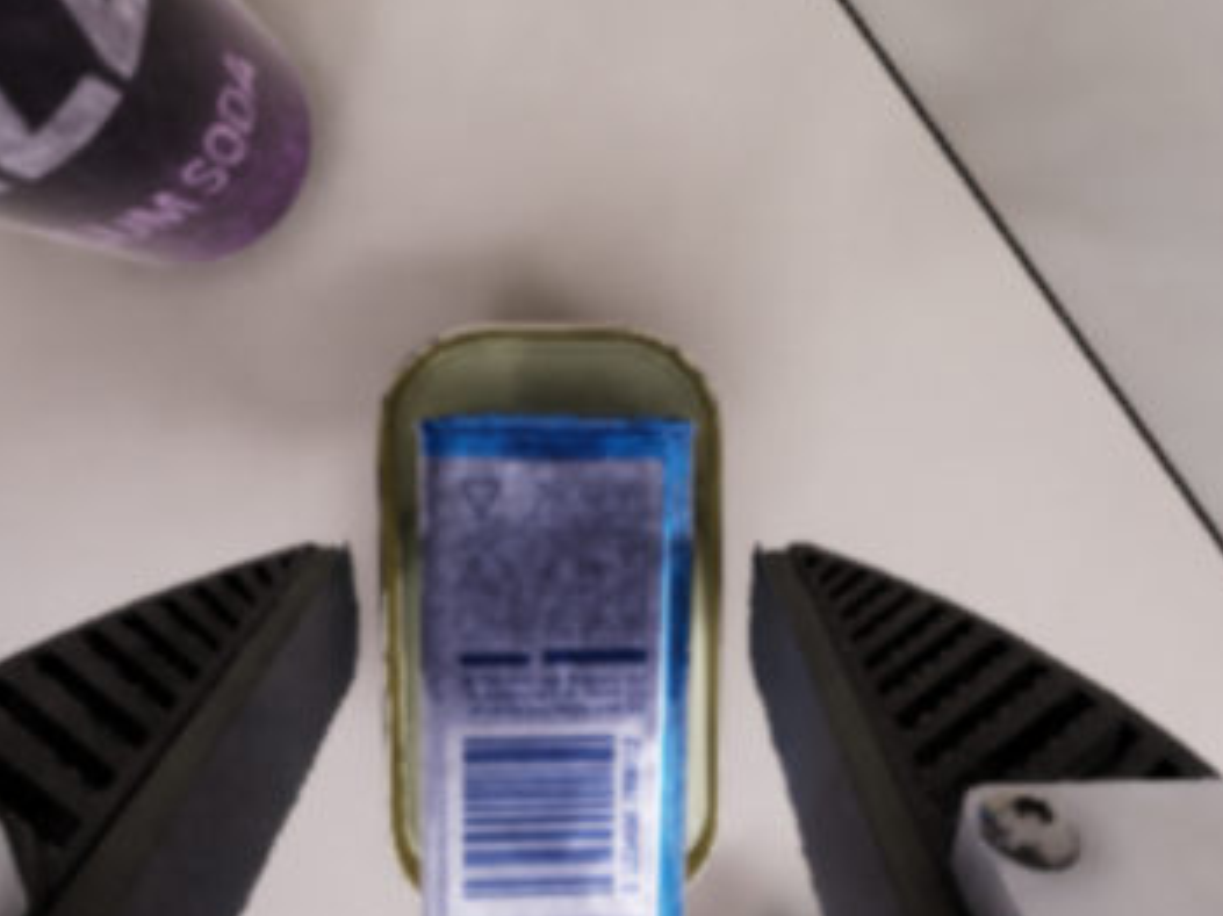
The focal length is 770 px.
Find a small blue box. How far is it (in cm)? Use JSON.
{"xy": [510, 496], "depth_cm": 10.4}
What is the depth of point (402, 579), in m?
0.126
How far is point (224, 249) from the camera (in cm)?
15.6
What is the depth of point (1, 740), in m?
0.075
